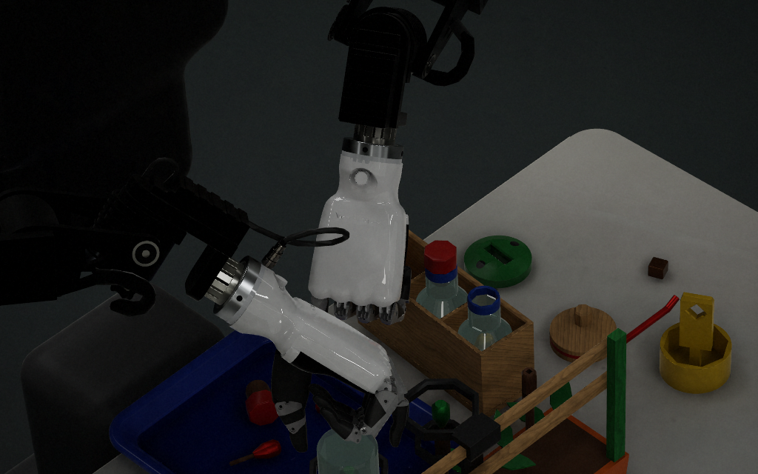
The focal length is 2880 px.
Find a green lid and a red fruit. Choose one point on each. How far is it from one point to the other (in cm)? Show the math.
Green lid: at (520, 256), depth ≈ 278.6 cm
Red fruit: at (265, 452), depth ≈ 260.7 cm
Gap across the image ≈ 29.8 cm
Depth gap = 278.6 - 260.7 = 17.9 cm
Total distance = √(gap across the image² + depth gap²) = √(29.8² + 17.9²) = 34.8 cm
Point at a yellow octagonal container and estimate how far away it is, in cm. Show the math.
Location: (682, 361)
Opposite edges: (660, 341), (732, 344)
Size in the image = √((732 - 660)² + (344 - 341)²) = 72 px
Actual size ≈ 6.6 cm
Depth = focal length × actual size / size in the image = 2880 × 6.6 / 72 = 264.0 cm
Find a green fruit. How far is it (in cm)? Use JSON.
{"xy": [442, 413], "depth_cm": 239.6}
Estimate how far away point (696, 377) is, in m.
2.642
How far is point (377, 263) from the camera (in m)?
2.495
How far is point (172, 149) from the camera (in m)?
2.652
